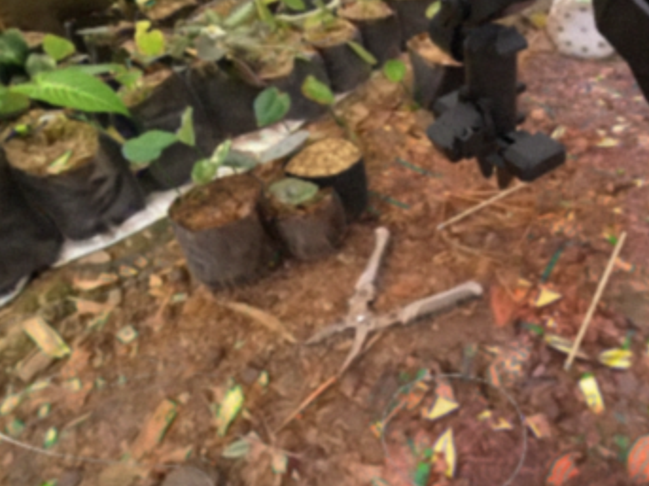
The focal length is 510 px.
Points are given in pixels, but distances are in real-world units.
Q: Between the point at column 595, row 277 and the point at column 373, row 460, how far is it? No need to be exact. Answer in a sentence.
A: I'd say 0.32 meters.
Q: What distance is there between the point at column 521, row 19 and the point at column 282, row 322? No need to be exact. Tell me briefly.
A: Estimated: 0.82 meters.
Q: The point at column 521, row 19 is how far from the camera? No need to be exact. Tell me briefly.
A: Roughly 1.00 meters.
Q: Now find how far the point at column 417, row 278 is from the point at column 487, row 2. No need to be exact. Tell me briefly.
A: About 0.32 meters.
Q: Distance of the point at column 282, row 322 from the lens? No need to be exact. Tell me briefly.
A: About 0.61 meters from the camera.
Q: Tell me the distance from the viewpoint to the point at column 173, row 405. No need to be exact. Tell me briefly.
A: Around 0.57 meters.
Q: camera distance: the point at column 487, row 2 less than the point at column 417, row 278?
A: Yes.
